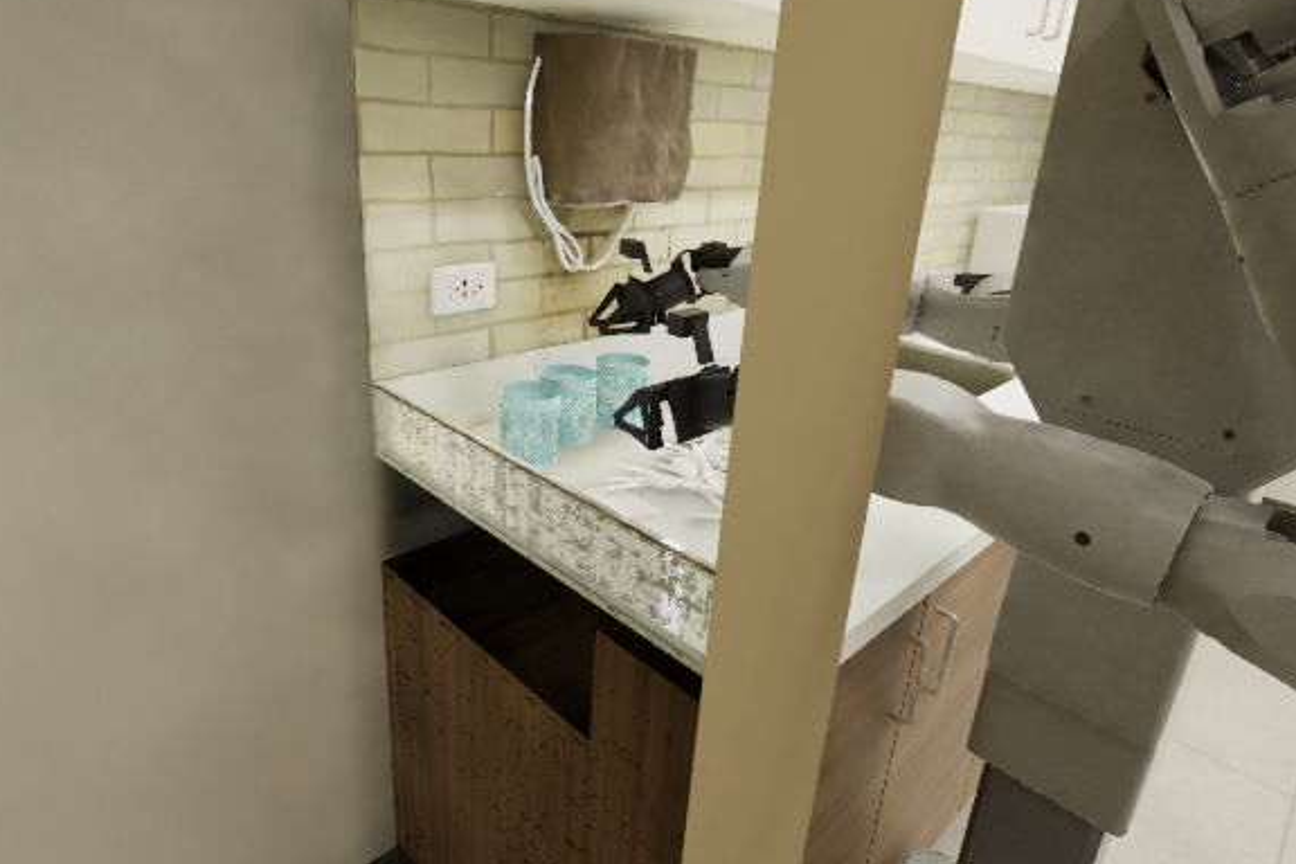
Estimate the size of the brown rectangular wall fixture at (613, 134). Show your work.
Actual size ≈ 23.4 cm
Edges: (612, 204), (615, 36)
Apparent size = sqrt((615 - 612)^2 + (204 - 36)^2) = 168 px
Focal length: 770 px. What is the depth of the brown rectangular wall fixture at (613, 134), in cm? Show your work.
Depth = focal length * actual size / apparent size = 770 * 23.4 / 168 = 107.2 cm
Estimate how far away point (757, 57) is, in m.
1.53
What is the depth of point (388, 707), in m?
1.35
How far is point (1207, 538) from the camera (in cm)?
50.1
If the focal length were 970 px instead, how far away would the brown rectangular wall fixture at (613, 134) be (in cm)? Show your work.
Depth = focal length * actual size / apparent size = 970 * 23.4 / 168 = 135.1 cm
